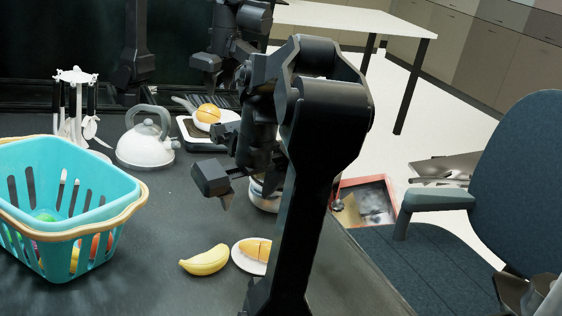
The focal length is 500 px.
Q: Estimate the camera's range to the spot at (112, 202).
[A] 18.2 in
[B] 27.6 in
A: B
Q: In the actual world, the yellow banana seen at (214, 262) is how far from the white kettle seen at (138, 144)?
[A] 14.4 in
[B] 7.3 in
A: A
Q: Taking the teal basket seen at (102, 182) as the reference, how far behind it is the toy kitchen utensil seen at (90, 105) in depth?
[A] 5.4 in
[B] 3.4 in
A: A
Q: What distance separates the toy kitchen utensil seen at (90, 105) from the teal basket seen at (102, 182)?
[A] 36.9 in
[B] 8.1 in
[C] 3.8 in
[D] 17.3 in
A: B
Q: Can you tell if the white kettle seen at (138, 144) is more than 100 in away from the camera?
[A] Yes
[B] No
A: B
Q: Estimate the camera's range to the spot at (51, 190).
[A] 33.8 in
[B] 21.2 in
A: A
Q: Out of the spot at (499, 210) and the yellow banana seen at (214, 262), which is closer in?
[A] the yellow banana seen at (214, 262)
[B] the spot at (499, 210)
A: A
